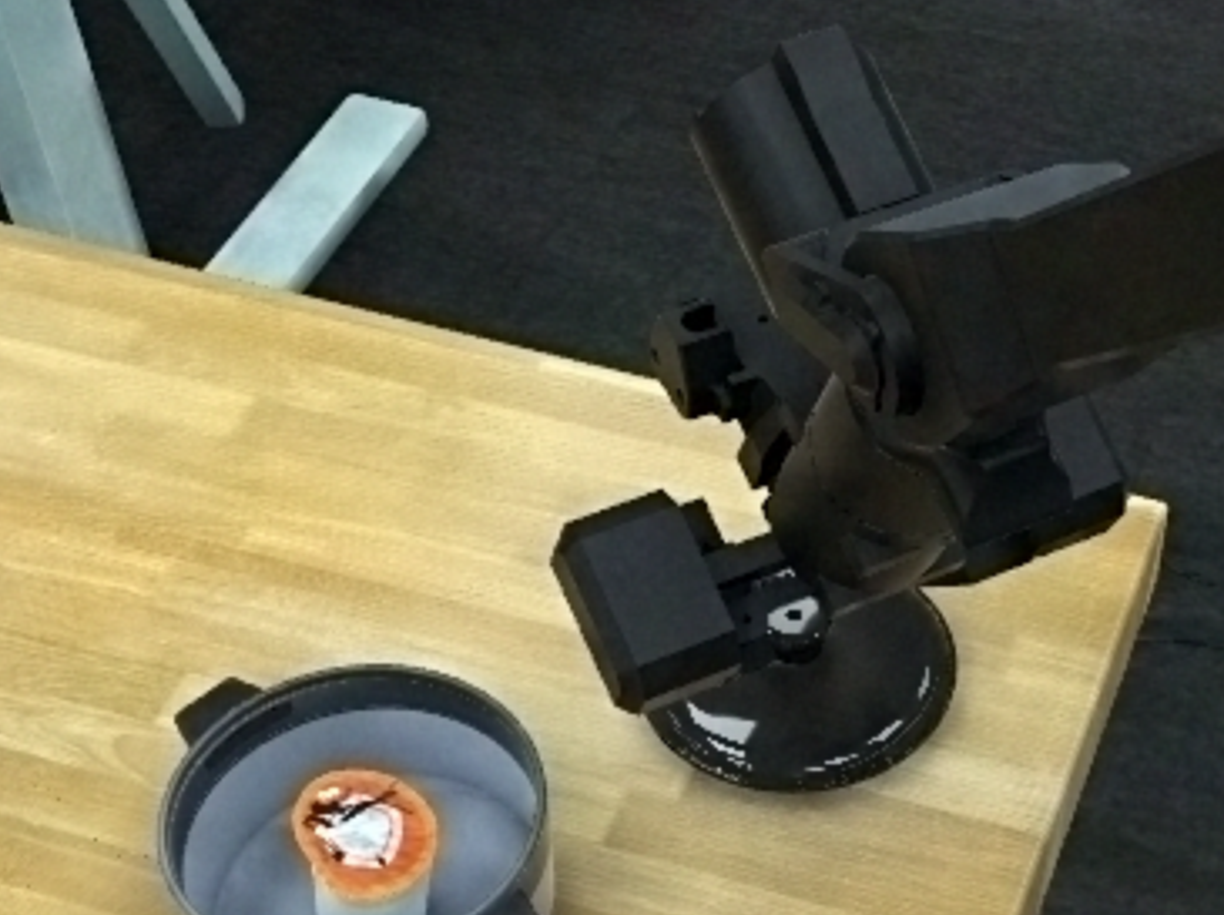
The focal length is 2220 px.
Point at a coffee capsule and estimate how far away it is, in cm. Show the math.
Location: (373, 846)
Edges: (312, 873), (439, 840)
Span in the image = sqrt((439 - 312)^2 + (873 - 840)^2) = 131 px
Physical span: about 4.1 cm
Depth = focal length * physical span / span in the image = 2220 * 4.1 / 131 = 69.5 cm
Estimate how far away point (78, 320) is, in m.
0.95
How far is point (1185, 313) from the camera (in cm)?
44.3
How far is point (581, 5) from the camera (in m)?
2.33
